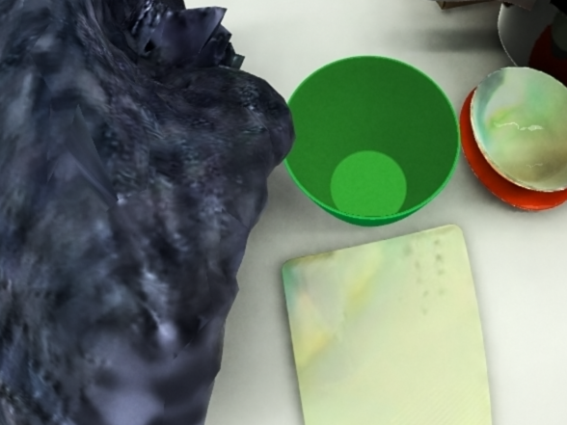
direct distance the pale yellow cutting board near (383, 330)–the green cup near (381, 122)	0.118 metres.
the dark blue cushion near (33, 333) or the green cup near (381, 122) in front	The dark blue cushion.
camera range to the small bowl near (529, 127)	0.193 metres.
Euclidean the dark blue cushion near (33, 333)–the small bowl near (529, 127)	0.277 metres.
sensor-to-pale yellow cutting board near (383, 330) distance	0.186 metres.
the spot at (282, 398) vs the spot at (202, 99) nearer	The spot at (202, 99).
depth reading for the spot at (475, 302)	0.178 metres.
